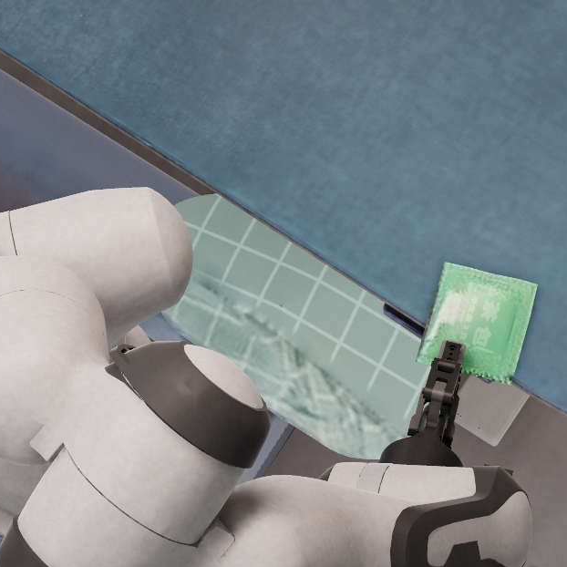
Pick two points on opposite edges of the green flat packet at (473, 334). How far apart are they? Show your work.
Actual span ≈ 9.5 cm
Endpoints: (464, 372), (489, 272)
Apparent span = sqrt((489 - 464)^2 + (372 - 272)^2) = 103 px
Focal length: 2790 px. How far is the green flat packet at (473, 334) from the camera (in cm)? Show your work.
Depth = focal length * actual span / apparent span = 2790 * 9.5 / 103 = 257.3 cm
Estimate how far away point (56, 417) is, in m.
1.87
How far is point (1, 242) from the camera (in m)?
2.11
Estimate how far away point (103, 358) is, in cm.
191.9
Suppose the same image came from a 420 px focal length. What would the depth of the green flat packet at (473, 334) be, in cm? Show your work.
Depth = focal length * actual span / apparent span = 420 * 9.5 / 103 = 38.7 cm
